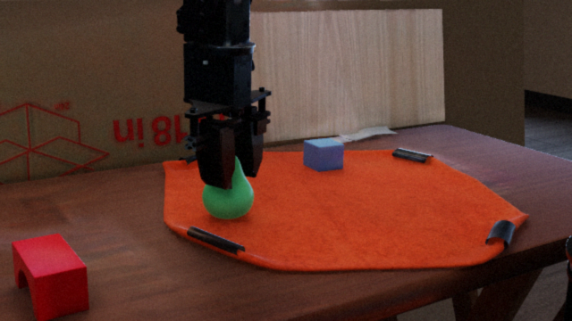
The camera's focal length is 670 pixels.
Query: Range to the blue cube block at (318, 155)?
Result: 65.9 cm.
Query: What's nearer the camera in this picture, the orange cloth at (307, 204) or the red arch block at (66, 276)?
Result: The red arch block.
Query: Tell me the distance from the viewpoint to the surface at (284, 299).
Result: 41.3 cm.
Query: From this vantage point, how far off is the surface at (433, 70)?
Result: 88.4 cm.
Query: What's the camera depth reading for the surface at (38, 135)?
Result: 62.9 cm.
